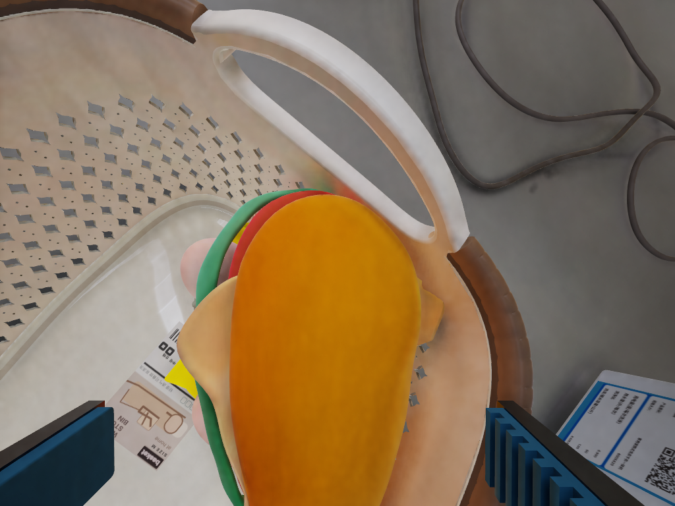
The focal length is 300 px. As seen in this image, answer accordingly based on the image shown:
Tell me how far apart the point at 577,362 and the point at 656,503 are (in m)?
0.132

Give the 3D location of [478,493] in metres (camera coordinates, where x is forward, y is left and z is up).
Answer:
(0.094, -0.044, -0.075)

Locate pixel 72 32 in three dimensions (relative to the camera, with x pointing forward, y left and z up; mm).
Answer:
(103, 90, 75)

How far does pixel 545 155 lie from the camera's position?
0.310 m

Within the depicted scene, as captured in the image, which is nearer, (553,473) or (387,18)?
(553,473)

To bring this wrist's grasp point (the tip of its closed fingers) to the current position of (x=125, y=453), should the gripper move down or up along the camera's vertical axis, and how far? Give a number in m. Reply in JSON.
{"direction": "down", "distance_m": 0.087}

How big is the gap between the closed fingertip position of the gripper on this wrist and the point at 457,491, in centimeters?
6.8

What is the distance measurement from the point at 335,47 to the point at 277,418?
0.102m

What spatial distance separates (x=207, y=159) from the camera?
0.182 metres

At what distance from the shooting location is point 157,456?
196 mm

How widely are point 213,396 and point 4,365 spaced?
20.7 centimetres

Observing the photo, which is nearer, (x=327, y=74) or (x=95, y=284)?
(x=327, y=74)

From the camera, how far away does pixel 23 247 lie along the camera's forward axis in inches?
6.33

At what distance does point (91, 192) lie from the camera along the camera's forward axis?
6.72 inches

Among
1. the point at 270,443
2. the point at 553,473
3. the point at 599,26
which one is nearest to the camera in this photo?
the point at 553,473

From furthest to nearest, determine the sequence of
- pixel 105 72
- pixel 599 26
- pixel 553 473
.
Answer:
pixel 599 26
pixel 105 72
pixel 553 473

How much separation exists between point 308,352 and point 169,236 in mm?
189

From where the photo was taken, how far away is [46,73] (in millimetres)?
111

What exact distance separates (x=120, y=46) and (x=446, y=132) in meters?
0.262

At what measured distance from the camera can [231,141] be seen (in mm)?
151

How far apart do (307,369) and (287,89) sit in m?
0.257

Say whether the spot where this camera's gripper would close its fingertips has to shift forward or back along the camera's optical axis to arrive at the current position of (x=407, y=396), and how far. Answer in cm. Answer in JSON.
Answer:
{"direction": "forward", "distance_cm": 5.1}

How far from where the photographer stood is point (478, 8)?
1.060 ft

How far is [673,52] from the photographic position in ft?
1.230

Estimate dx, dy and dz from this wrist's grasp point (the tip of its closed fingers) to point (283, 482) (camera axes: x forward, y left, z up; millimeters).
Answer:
(11, 6, -18)

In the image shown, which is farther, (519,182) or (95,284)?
(519,182)

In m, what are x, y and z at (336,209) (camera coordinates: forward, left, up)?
(0.097, 0.000, 0.014)
